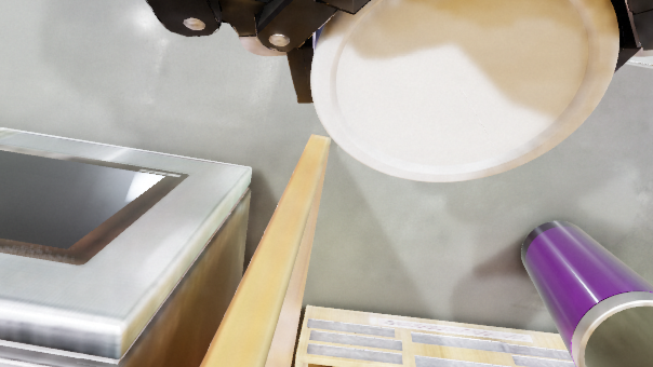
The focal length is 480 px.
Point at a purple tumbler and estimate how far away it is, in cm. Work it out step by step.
Position in the image: (623, 323)
Edges: (570, 356), (636, 272)
Apparent size = sqrt((636 - 570)^2 + (356 - 272)^2) = 107 px
Actual size: about 8.2 cm
Depth = focal length * actual size / apparent size = 480 * 8.2 / 107 = 36.8 cm
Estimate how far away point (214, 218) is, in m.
0.347
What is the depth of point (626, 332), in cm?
39.3
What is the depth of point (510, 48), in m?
0.118
